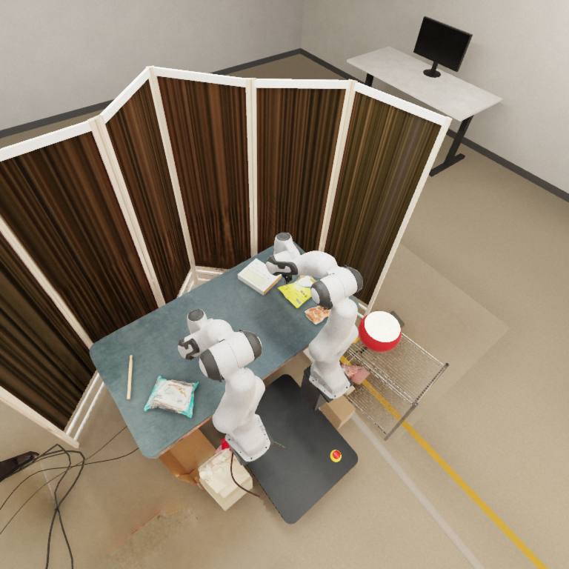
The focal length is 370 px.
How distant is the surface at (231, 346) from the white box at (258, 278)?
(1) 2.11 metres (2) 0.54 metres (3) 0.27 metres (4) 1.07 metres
(4)
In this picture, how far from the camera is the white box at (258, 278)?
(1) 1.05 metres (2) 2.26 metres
(2)
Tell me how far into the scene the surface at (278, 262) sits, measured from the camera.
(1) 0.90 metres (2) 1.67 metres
(2)
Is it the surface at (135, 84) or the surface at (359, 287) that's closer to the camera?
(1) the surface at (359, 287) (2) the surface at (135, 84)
(1)
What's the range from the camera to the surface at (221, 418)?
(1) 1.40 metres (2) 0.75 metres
(1)
